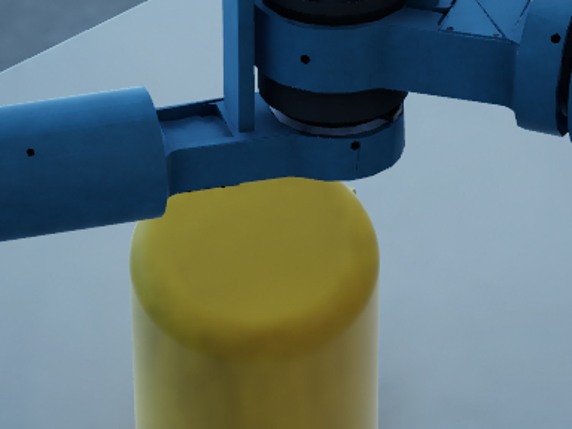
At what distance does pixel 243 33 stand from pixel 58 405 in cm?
46.0

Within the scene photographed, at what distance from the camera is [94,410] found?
1.89 m

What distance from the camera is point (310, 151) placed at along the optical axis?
1532 millimetres

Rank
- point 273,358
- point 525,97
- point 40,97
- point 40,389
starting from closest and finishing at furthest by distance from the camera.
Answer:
point 525,97, point 273,358, point 40,389, point 40,97

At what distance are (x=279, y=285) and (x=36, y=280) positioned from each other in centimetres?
34.6

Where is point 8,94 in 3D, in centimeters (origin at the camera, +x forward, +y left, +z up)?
(203.4, 18.7, 8.1)

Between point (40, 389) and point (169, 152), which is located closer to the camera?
point (169, 152)

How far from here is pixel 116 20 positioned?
2.07m

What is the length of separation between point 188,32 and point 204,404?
0.46 metres

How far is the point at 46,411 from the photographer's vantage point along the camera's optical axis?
6.202 ft

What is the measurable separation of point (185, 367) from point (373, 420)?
0.16 metres

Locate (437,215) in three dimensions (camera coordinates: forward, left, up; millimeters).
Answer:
(1978, -99, 0)

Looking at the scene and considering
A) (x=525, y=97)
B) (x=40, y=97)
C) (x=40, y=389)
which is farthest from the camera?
(x=40, y=97)

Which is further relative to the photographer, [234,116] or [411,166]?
[411,166]

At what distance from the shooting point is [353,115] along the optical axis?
1.52 meters

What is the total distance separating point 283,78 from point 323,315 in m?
0.17

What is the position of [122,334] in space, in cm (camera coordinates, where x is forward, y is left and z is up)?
(192.4, 10.4, -7.6)

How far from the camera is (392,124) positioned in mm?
1539

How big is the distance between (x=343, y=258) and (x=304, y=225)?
1.19 inches

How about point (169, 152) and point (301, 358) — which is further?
point (301, 358)

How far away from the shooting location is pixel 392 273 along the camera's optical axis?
6.401ft

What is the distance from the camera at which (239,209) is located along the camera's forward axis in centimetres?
166.8

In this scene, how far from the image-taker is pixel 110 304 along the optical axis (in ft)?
6.36
